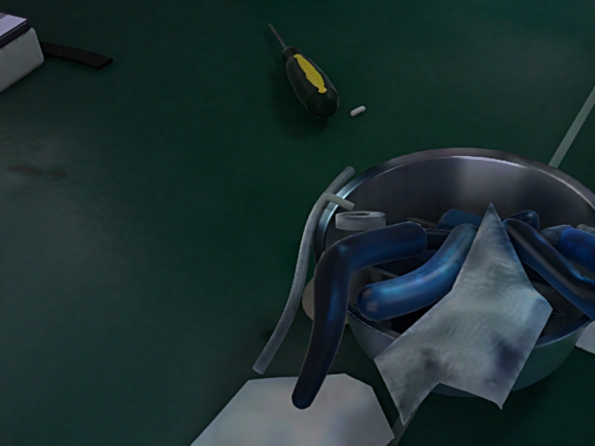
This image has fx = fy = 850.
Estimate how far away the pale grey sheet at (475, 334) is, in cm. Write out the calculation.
Physical size ~ 4.5 cm
Opposite edges: (435, 304), (521, 369)
Apparent size = sqrt((521 - 435)**2 + (369 - 304)**2) = 108 px
Distance from the camera = focal length * physical size / apparent size = 850 * 4.5 / 108 = 35.4 cm
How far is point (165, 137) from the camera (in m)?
0.586
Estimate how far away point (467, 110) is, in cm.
57.8
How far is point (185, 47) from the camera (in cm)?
67.9
